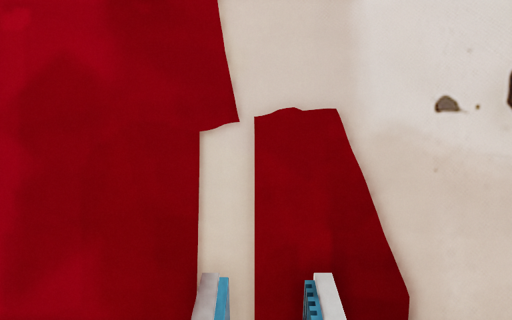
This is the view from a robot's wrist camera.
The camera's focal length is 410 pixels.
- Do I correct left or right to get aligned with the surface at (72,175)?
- Easy: left.
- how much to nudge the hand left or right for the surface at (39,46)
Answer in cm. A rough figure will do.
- Roughly 10 centimeters left.
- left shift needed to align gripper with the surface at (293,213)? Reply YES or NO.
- NO.
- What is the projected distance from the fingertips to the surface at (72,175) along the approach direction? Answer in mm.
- Looks like 53 millimeters.
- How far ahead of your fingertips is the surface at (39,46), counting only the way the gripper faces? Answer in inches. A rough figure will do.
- Around 3 inches to go.
